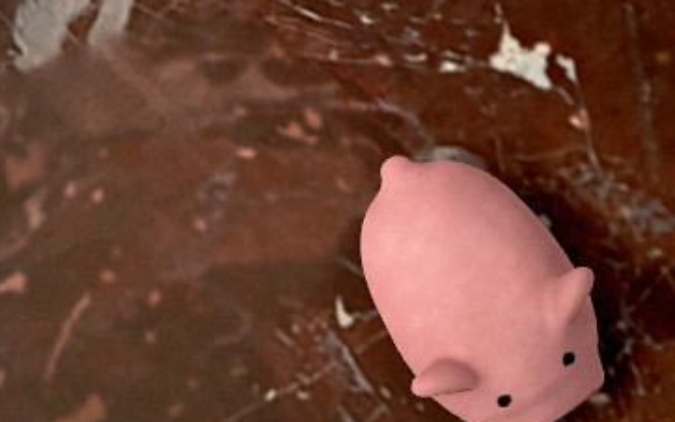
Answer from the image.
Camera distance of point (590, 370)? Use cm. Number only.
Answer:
19.6
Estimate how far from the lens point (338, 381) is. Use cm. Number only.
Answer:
21.5
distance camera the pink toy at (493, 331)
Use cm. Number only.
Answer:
18.8
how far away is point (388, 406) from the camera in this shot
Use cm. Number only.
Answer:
21.3
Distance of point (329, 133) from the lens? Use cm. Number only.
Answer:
22.3
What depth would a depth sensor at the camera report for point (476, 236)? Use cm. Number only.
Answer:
19.1
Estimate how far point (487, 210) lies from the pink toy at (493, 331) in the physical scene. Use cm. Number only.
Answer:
1.9
